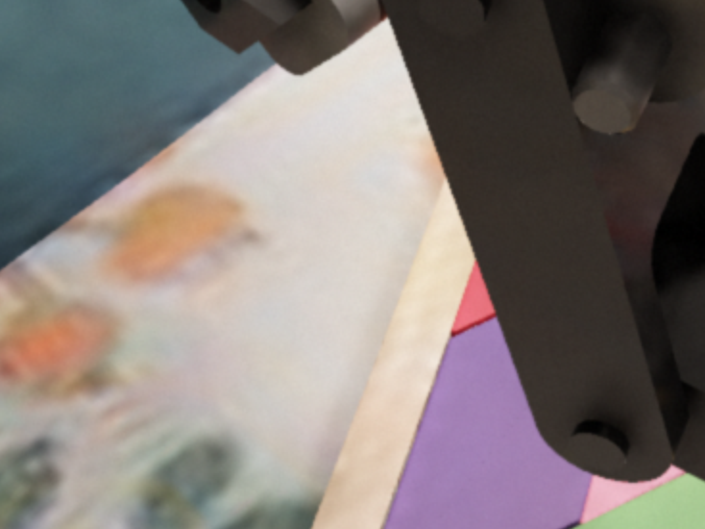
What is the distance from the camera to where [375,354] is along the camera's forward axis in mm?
269

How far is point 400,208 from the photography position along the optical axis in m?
0.287

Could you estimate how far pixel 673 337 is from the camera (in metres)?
0.152

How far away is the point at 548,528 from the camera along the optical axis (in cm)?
23.9

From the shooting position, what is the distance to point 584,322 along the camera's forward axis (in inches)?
5.57

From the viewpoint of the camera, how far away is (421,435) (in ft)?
0.820

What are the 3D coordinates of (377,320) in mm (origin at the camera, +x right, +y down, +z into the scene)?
(4, 8, 273)

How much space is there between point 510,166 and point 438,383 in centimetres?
12.6

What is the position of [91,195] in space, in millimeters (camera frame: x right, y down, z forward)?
(-43, -11, 296)

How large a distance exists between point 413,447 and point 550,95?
0.130 metres

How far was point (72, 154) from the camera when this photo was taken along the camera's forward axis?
0.992 ft

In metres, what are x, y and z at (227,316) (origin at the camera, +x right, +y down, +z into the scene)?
(-0.019, 0.008, 0.276)

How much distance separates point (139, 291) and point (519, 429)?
67mm

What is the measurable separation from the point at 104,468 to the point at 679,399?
0.420 ft

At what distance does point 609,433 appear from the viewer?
0.491 feet

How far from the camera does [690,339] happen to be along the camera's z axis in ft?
0.501
